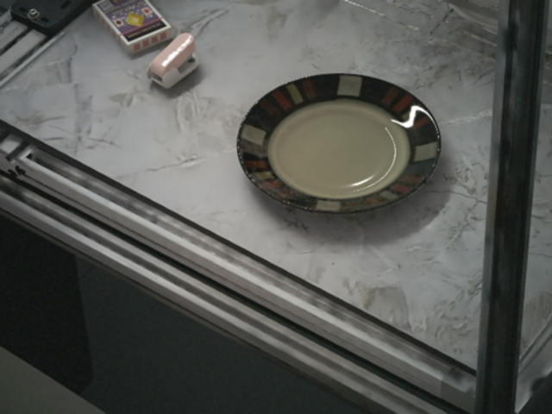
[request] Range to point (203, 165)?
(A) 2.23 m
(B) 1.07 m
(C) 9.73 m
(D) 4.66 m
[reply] A
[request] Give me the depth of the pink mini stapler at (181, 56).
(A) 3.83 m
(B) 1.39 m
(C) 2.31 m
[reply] C
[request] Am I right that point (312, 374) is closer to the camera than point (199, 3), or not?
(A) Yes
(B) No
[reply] A
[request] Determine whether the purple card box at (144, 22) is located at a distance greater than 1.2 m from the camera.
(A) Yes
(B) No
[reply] A
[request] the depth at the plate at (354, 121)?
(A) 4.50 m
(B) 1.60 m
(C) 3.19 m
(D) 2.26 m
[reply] D
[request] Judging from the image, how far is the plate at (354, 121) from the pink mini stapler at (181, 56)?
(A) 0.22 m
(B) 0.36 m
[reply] A
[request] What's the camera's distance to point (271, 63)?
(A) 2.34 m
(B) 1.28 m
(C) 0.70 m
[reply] A
